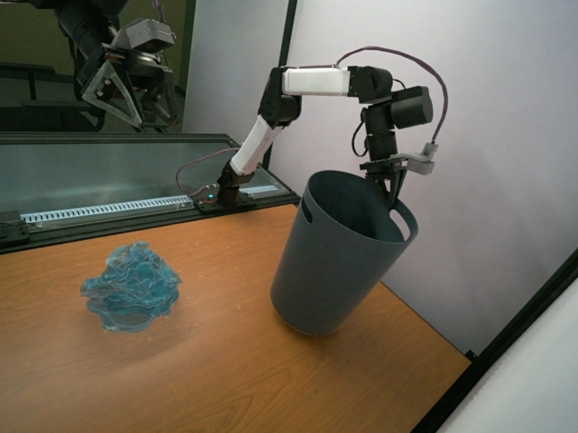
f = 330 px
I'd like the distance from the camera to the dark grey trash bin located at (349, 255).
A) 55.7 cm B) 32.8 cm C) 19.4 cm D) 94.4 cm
A) 55.7 cm
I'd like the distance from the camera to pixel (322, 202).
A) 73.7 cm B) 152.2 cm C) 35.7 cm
A) 73.7 cm
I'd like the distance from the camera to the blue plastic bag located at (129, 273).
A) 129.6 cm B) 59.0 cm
B) 59.0 cm
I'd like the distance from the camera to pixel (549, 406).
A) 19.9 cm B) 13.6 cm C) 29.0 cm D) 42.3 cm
B) 13.6 cm
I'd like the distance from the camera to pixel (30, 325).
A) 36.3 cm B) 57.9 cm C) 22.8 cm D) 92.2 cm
B) 57.9 cm
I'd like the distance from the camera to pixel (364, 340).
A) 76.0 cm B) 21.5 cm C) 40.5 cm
A) 76.0 cm
